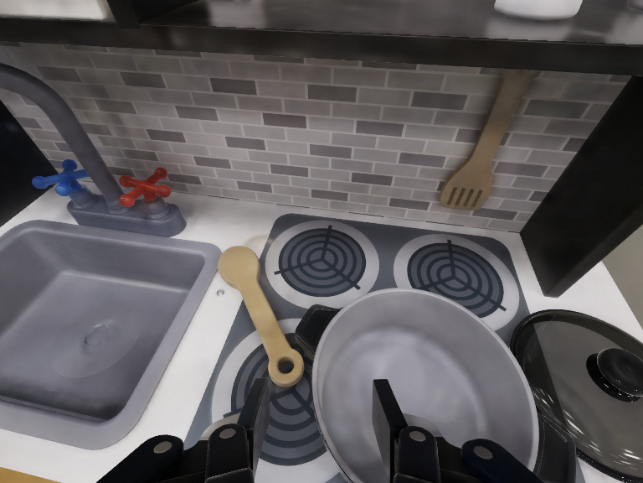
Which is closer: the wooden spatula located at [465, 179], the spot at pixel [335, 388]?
The spot at pixel [335, 388]
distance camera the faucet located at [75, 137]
10.2 inches
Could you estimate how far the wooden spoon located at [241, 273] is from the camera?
11.0 inches
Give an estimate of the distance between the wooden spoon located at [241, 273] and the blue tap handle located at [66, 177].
8.3 inches
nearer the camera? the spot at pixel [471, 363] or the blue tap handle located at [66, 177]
The spot at pixel [471, 363]
